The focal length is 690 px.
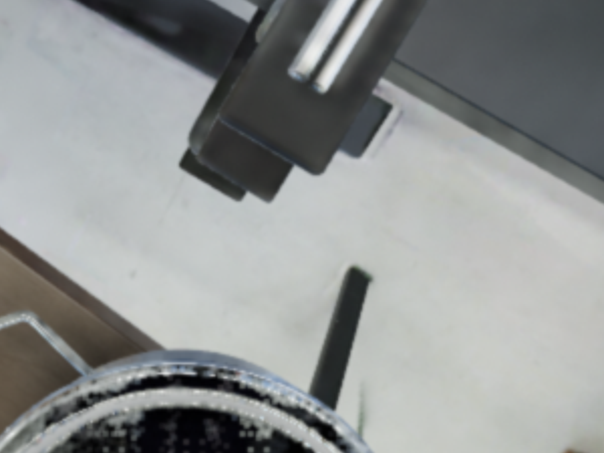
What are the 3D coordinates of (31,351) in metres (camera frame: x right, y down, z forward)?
(-0.066, 0.030, 0.159)

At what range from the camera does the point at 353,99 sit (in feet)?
0.277

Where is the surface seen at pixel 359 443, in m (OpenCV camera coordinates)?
(0.011, 0.043, 0.138)

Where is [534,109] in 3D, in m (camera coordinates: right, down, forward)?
(0.041, -0.021, 0.137)

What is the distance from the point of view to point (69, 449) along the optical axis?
0.432 ft

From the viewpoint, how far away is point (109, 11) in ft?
2.504

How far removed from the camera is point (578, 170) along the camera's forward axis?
14.2cm

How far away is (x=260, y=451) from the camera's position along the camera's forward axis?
5.42 inches

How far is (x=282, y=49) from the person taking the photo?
0.271 ft

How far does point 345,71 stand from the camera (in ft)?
0.276

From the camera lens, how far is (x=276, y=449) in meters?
0.138

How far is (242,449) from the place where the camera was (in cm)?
13.7
